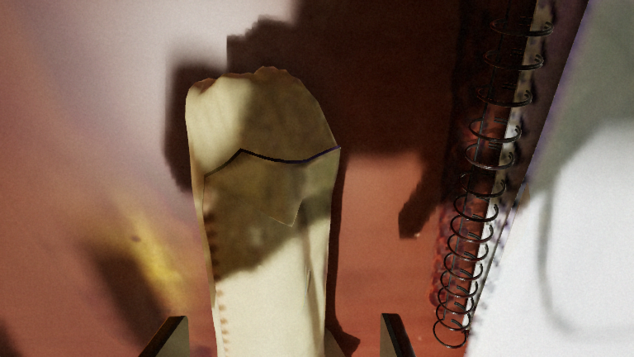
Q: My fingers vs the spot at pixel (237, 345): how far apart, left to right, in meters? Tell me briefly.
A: 0.022 metres left or so.
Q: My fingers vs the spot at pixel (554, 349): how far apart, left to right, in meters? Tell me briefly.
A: 0.142 metres right or so.
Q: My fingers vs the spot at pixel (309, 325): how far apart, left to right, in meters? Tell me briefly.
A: 0.009 metres right or so.
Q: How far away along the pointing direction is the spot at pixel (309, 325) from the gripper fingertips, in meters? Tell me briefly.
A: Roughly 0.013 metres.
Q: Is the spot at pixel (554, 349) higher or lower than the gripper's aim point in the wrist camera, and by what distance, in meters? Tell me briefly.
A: Looks like 0.038 metres down.
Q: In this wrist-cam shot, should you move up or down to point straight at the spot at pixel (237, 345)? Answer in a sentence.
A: That's a move down.
